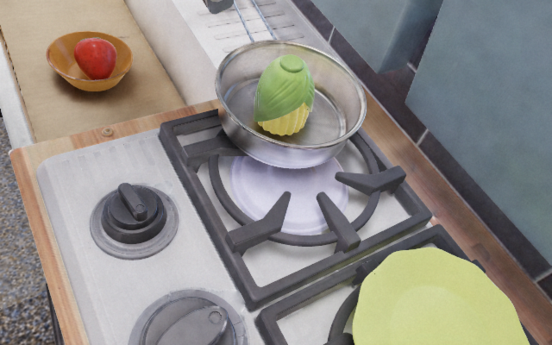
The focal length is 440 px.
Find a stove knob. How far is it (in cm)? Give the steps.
Pixel: (138, 226)
Opposite edges: (104, 205), (164, 225)
Size in pixels = sqrt((164 - 104)**2 + (225 - 205)**2) = 63 px
True size ~ 3.5 cm
Distance from the camera = focal length * true size / size in pixels = 440 * 3.5 / 63 = 24.4 cm
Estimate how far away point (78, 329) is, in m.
0.227
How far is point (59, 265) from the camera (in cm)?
24.5
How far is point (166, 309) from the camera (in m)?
0.218
